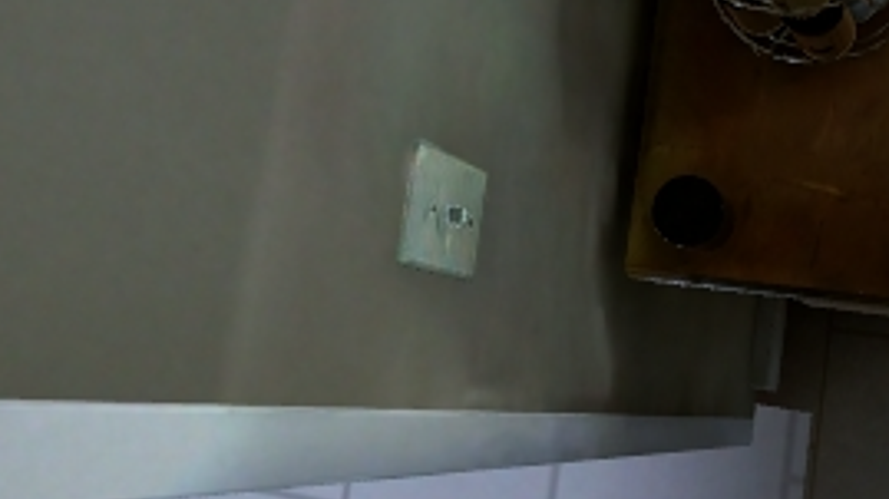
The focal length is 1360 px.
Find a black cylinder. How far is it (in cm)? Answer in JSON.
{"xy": [685, 223], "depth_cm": 103.3}
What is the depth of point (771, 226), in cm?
105.4
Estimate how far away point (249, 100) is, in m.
0.592
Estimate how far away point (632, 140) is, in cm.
117.2
